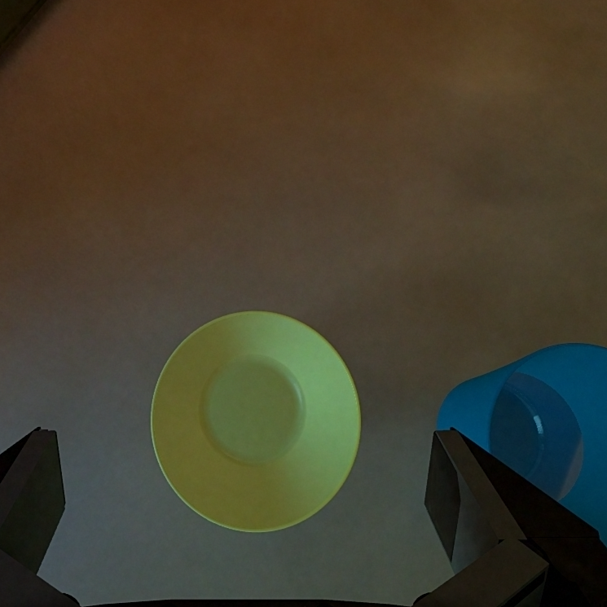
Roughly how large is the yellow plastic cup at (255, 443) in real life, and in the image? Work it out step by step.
True size ~ 8.2 cm
Opposite edges: (255, 311), (255, 532)
Apparent size = 532 - 311 = 221 px
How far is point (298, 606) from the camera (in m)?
0.078
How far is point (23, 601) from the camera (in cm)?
9.2
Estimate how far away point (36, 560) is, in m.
0.127
